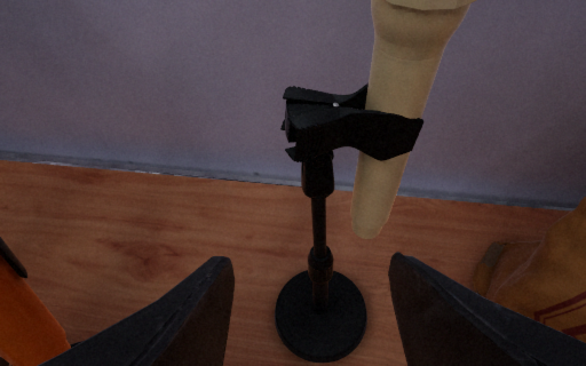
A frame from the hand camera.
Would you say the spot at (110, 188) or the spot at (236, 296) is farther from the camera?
The spot at (110, 188)

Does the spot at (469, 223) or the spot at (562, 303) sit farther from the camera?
The spot at (469, 223)

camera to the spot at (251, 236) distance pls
54 cm

